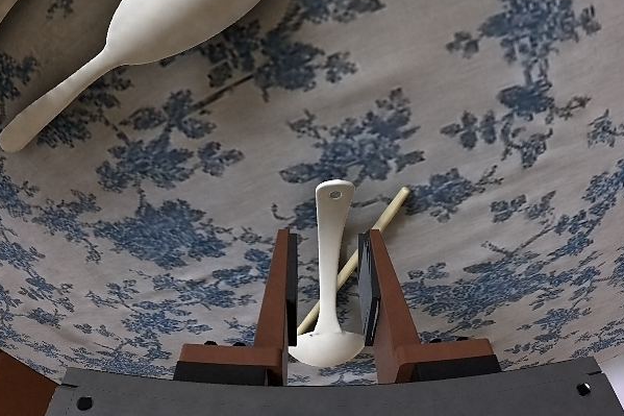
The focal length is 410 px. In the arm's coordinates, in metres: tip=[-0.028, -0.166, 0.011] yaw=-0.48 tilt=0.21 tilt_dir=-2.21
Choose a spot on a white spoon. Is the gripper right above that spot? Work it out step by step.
White spoon: pixel (320, 344)
Where the gripper would land: (327, 211)
Gap right in the image: about 0.000 m
Gap up in the image: about -0.099 m
Image right, in the arm's axes = (cos(yaw), sin(yaw)) = (cos(-0.48), sin(-0.48)) = (0.887, -0.462)
Image up, in the arm's axes = (-sin(yaw), cos(yaw)) = (0.462, 0.887)
Move = gap right * image right + gap up * image up = 0.000 * (0.887, -0.462) + (-0.099) * (0.462, 0.887) = (-0.046, -0.088) m
Target = tip + move = (-0.028, -0.166) + (-0.046, -0.088) = (-0.074, -0.254) m
Distance to move = sqrt((-0.046)^2 + (-0.088)^2) = 0.099 m
Lined up (within 0.02 m)? 0.099 >= 0.02, so no
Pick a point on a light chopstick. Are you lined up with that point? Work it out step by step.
Light chopstick: pixel (397, 204)
Where the gripper would land: (327, 211)
Gap right in the image: about 0.032 m
Gap up in the image: about 0.001 m
Image right, in the arm's axes = (cos(yaw), sin(yaw)) = (cos(-0.48), sin(-0.48)) = (0.887, -0.462)
Image up, in the arm's axes = (-sin(yaw), cos(yaw)) = (0.462, 0.887)
Move = gap right * image right + gap up * image up = 0.032 * (0.887, -0.462) + 0.001 * (0.462, 0.887) = (0.029, -0.014) m
Target = tip + move = (-0.028, -0.166) + (0.029, -0.014) = (0.001, -0.180) m
Distance to move = sqrt(0.029^2 + (-0.014)^2) = 0.032 m
Lined up (within 0.02 m)? 0.032 >= 0.02, so no
